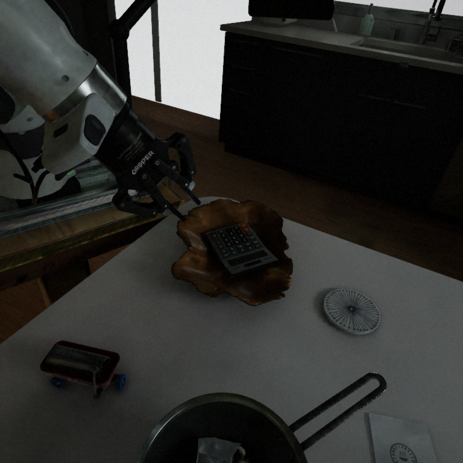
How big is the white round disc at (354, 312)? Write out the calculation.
True size ≈ 10.2 cm
Opposite edges: (324, 298), (377, 324)
Apparent size = √((377 − 324)² + (324 − 298)²) = 59 px
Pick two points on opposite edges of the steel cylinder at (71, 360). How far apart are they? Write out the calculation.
True size ≈ 8.5 cm
Opposite edges: (47, 355), (109, 369)
Apparent size = √((109 − 47)² + (369 − 355)²) = 64 px
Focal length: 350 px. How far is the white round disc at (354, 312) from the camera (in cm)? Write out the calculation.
Distance from the camera = focal length × true size ÷ apparent size = 350 × 10.2 ÷ 59 = 60.5 cm
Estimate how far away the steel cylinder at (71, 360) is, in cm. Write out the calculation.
Distance from the camera = focal length × true size ÷ apparent size = 350 × 8.5 ÷ 64 = 46.5 cm
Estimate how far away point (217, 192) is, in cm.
237.8
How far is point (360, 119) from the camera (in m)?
2.173
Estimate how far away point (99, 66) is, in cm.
37.8
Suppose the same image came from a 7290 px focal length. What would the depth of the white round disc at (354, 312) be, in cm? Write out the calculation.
Distance from the camera = focal length × true size ÷ apparent size = 7290 × 10.2 ÷ 59 = 1260.3 cm
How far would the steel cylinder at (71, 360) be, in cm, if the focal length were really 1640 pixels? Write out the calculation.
Distance from the camera = focal length × true size ÷ apparent size = 1640 × 8.5 ÷ 64 = 217.8 cm
